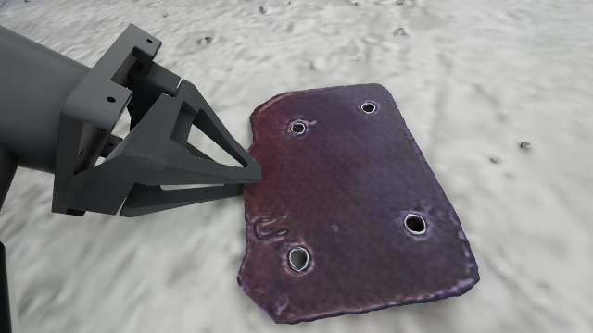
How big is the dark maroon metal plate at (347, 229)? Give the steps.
Real size: about 20.0 cm
Edges: (328, 87), (363, 313)
Size in the image = sqrt((363 - 328)^2 + (313 - 87)^2) = 229 px
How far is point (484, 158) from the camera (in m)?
0.18
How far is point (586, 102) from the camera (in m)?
0.20
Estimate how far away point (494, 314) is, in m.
0.12
